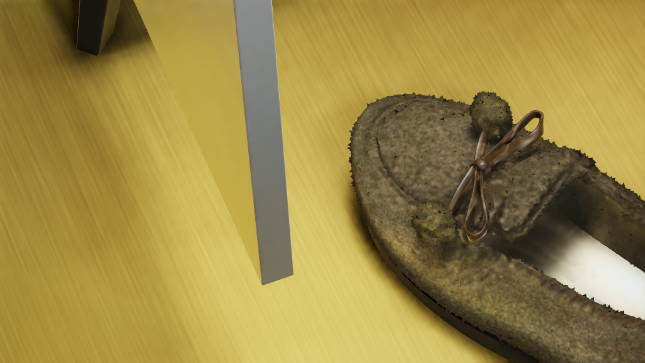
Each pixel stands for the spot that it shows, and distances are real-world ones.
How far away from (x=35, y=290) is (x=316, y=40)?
0.211 meters

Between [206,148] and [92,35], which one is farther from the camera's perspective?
[92,35]

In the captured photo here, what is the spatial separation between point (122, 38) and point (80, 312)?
0.574ft

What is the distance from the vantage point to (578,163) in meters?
1.210

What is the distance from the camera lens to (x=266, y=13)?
3.214 feet

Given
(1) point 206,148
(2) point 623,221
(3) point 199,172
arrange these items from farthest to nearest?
(3) point 199,172 > (2) point 623,221 > (1) point 206,148

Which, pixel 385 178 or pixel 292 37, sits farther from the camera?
pixel 292 37

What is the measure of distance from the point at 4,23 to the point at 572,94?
0.310 meters

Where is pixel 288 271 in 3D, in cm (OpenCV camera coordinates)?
(-1.5, 4.0, 112.6)

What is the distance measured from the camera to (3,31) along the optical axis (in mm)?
1382

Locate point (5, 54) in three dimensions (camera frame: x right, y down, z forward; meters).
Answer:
(-0.171, -0.068, 1.373)

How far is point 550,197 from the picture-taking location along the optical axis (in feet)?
3.927

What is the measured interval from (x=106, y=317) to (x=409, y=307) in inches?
5.96

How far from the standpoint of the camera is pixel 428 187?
48.91 inches

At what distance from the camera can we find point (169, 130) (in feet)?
4.395

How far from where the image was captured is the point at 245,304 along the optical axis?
1.275 m

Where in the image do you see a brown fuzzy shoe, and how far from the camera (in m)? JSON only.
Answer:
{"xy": [458, 183], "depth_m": 1.235}

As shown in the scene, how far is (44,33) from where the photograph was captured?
1.380 meters
